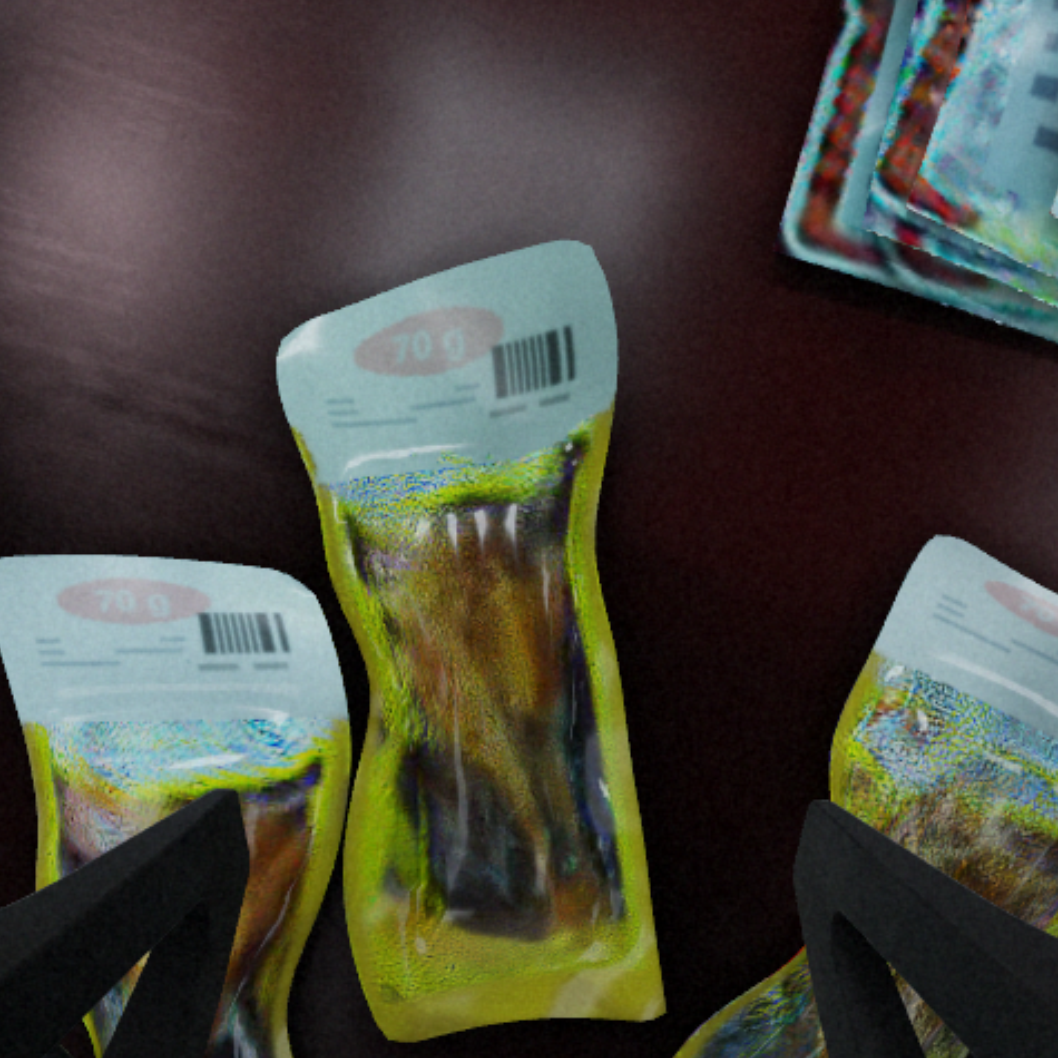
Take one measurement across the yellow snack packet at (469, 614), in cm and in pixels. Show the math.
Actual size ≈ 17.6 cm
Edge pixels: (439, 271), (506, 1021)
Size in pixels = √((506 - 439)² + (1021 - 271)²) = 753 px
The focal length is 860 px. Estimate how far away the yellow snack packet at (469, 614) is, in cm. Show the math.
Depth = focal length · actual size / size in pixels = 860 · 17.6 / 753 = 20.1 cm
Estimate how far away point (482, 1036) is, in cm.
20.9
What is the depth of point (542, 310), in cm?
19.6
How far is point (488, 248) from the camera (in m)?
0.217
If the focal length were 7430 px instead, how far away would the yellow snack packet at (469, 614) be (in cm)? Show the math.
Depth = focal length · actual size / size in pixels = 7430 · 17.6 / 753 = 173.7 cm
